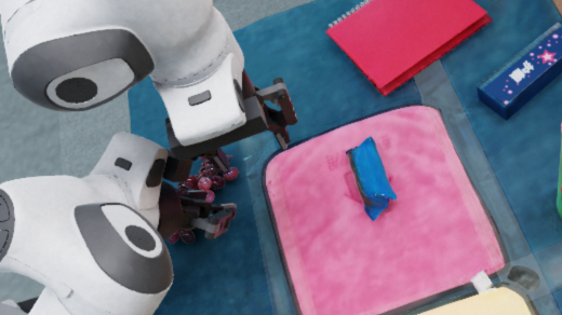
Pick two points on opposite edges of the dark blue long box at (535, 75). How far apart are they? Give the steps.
True size: about 6.5 cm
Endpoints: (517, 54), (545, 87)
Size in pixels = sqrt((545 - 517)^2 + (87 - 54)^2) = 43 px
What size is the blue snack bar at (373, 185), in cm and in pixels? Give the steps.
True size: about 10.2 cm
Endpoints: (357, 145), (383, 210)
Size in pixels = sqrt((383 - 357)^2 + (210 - 145)^2) = 70 px
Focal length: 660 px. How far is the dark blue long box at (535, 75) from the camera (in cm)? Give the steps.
Distance = focal length * true size / size in pixels = 660 * 6.5 / 43 = 99.8 cm
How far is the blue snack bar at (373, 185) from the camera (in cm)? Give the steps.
Distance = focal length * true size / size in pixels = 660 * 10.2 / 70 = 96.2 cm
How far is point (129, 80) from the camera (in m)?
0.560
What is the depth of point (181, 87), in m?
0.609
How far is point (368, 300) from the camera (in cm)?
86.5
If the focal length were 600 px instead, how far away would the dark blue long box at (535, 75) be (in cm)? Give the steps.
Distance = focal length * true size / size in pixels = 600 * 6.5 / 43 = 90.7 cm
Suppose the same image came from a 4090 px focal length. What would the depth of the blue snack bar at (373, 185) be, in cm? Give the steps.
Distance = focal length * true size / size in pixels = 4090 * 10.2 / 70 = 596.0 cm
